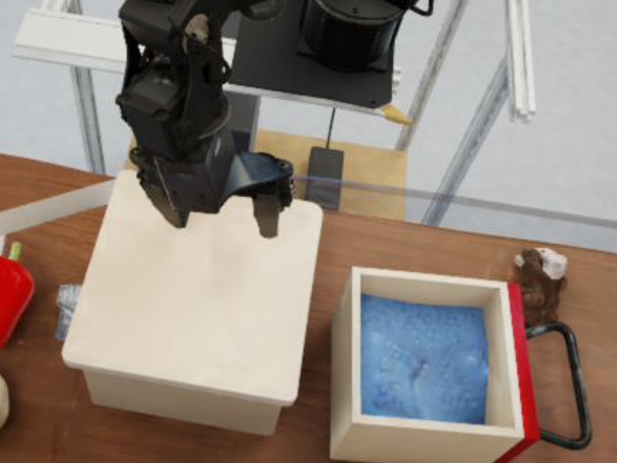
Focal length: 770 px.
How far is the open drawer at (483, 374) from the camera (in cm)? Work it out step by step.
Real size ≈ 18.6 cm
Edge pixels: (332, 362), (584, 383)
Size in the image = √((584 − 332)² + (383 − 362)²) = 253 px
Depth = focal length × real size / size in the image = 770 × 18.6 / 253 = 56.6 cm
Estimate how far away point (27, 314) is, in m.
0.602
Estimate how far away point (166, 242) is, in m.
0.529
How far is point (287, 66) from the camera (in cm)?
72.1
